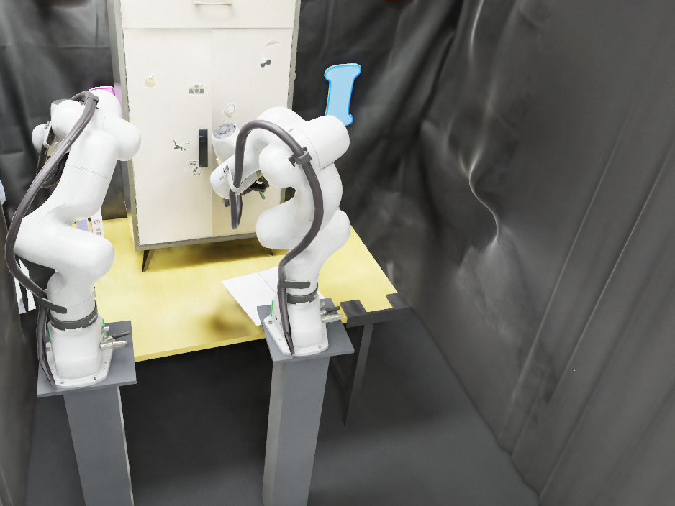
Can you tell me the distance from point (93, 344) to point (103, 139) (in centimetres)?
52.9

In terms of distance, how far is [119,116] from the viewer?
1741 mm

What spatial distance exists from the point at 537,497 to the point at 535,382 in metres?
0.505

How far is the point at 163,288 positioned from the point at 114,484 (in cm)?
68.2

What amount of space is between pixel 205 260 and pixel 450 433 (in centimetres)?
134.0

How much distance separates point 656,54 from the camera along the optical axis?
187.0 cm

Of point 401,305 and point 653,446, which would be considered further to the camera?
point 401,305

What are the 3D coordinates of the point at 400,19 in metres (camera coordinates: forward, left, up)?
(2.575, -0.250, 0.928)

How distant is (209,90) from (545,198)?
48.62 inches

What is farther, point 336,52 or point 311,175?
point 336,52

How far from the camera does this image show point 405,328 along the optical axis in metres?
3.432

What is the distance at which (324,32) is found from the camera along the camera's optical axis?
8.094 ft

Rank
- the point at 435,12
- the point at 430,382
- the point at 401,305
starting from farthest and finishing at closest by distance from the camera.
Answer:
the point at 430,382, the point at 435,12, the point at 401,305

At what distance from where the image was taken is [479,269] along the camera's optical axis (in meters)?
2.941

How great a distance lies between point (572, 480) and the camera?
8.069 feet

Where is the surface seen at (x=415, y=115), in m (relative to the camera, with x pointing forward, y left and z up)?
(2.895, -0.348, 0.614)

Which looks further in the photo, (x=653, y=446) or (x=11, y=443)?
(x=11, y=443)

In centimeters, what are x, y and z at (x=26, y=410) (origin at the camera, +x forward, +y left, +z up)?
(258.1, 123.9, -62.6)

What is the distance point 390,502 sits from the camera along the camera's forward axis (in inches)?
102.02

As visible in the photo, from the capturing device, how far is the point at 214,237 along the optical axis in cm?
241.6

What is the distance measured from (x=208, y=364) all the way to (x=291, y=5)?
1741 millimetres

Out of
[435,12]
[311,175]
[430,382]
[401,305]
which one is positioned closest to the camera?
[311,175]

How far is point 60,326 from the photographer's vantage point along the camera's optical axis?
5.450ft
